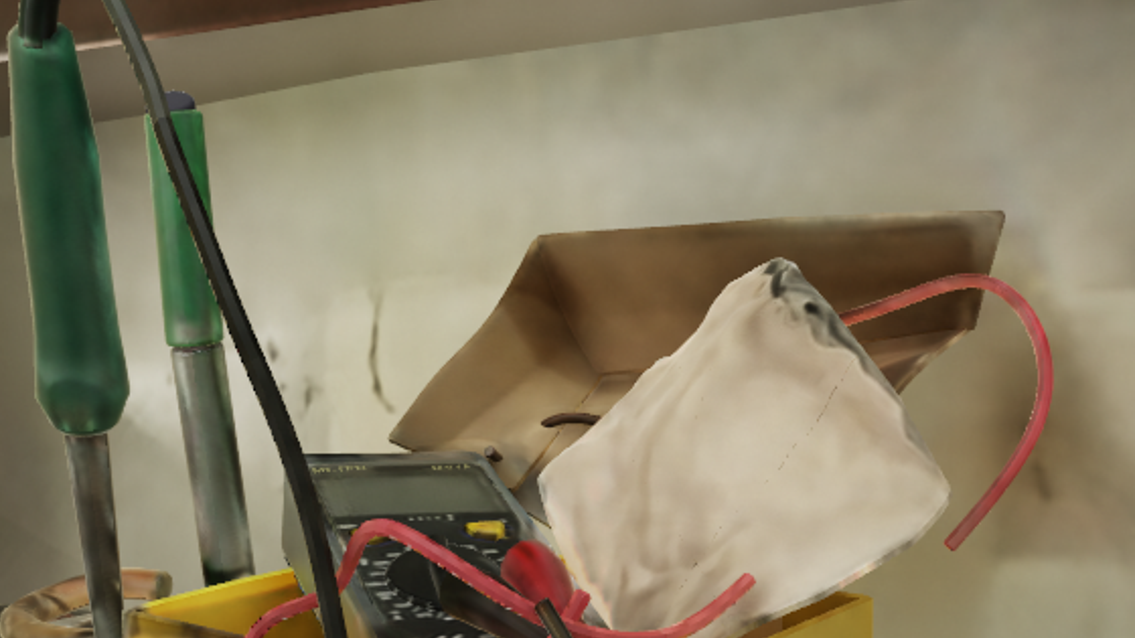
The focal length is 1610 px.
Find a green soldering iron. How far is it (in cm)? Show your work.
Pixel: (41, 92)
Endpoints: (30, 307), (115, 299)
Span in the image = sqrt((115 - 30)^2 + (307 - 299)^2) = 85 px
Real span: about 2.5 cm
Distance from the camera = focal length * real span / span in the image = 1610 * 2.5 / 85 = 47.4 cm
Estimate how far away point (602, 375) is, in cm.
59.5
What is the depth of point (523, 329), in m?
0.587
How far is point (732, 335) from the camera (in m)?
0.455
